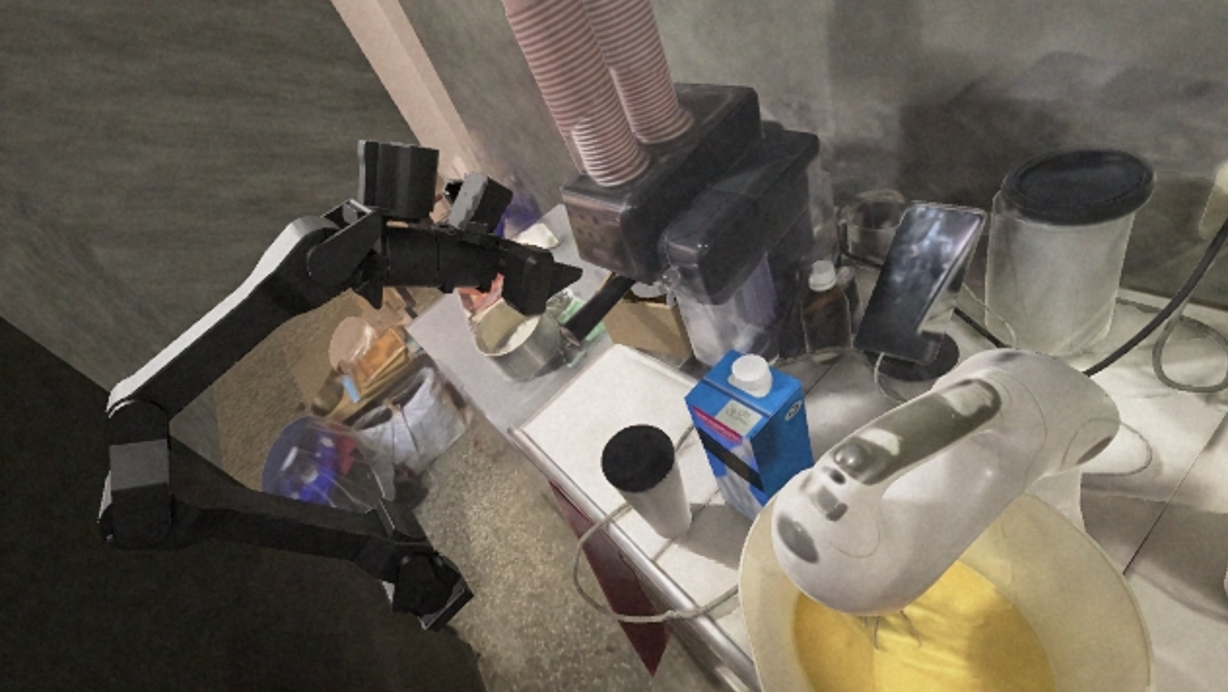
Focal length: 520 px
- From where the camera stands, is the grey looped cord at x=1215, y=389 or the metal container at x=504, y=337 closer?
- The grey looped cord is closer to the camera.
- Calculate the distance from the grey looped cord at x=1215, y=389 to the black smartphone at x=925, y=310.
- Estimated: 220 mm.
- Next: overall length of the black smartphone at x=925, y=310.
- around 177 mm
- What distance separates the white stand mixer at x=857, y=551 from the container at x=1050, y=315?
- Just about 446 mm.
